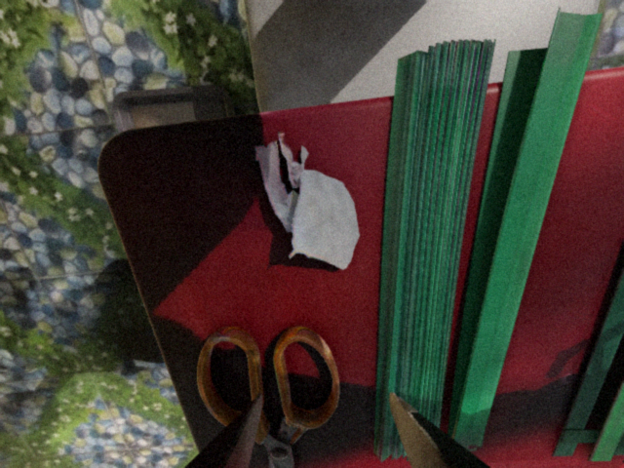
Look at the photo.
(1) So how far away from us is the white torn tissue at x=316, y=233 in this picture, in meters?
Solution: Around 0.130 m.
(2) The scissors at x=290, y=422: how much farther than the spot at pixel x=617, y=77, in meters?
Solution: By about 0.057 m.
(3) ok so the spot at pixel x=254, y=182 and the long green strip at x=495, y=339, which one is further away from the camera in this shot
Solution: The more distant is the long green strip at x=495, y=339.
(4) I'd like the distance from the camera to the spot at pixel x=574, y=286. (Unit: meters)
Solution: It's about 0.152 m away.
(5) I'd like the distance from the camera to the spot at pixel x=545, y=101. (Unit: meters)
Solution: It's 0.118 m away.
